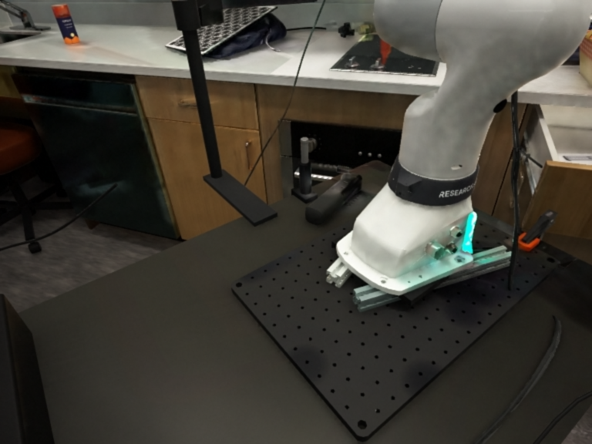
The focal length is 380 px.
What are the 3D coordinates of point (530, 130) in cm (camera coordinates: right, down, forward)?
(62.7, -24.4, 102.7)

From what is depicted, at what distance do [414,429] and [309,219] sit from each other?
0.415 meters

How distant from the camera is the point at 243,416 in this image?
462mm

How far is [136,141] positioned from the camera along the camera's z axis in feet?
4.872

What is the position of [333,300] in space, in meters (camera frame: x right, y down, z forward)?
(0.057, 0.119, 0.585)

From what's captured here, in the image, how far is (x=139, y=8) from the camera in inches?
72.36

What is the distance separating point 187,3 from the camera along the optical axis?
677 millimetres

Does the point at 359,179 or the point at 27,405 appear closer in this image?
the point at 27,405

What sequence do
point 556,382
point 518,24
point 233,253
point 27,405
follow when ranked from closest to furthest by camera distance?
point 518,24, point 27,405, point 556,382, point 233,253

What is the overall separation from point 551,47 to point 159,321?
0.594 meters

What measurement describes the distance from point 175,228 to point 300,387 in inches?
53.75

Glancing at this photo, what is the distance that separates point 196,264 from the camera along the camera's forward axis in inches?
26.86

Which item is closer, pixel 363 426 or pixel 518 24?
pixel 518 24

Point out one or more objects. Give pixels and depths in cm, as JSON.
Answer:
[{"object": "dishwasher door", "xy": [103, 151], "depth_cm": 158.3}, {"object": "dark grey elongated block", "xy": [345, 186], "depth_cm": 80.3}]

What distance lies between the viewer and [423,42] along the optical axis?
0.463 meters

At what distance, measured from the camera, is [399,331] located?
535mm

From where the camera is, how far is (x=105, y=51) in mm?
1484

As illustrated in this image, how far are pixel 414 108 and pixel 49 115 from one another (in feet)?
5.245
